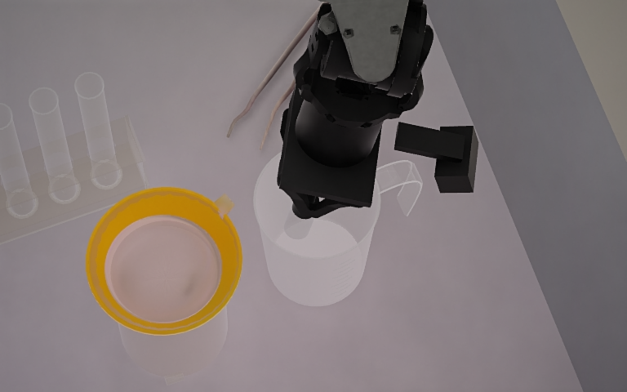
Quick one: depth of the yellow funnel located at (171, 268)? Reply in plain English. -> It's about 1.76 m away.
So how far away from us is the clear test tube located at (58, 145) in this picture? Reply in plain English. -> Close to 1.80 m.
At what distance from the camera does the surface at (446, 146) appear? Reply in plain English. -> It's roughly 1.69 m from the lens.
What depth does the camera see the surface at (402, 98) at? Reply in plain English. -> I'd estimate 1.63 m.
What's the camera depth reading for the surface at (215, 203)? Reply in plain English. -> 1.75 m or so.
How far from the surface at (215, 203) is the clear test tube located at (58, 145)? Reply in plain English. -> Estimated: 0.13 m.
Quick sanity check: the surface at (415, 37) more than 3 m out from the camera? -> no
What's the depth of the surface at (300, 187) in this frame? Reply in plain English. -> Somewhere near 1.66 m.
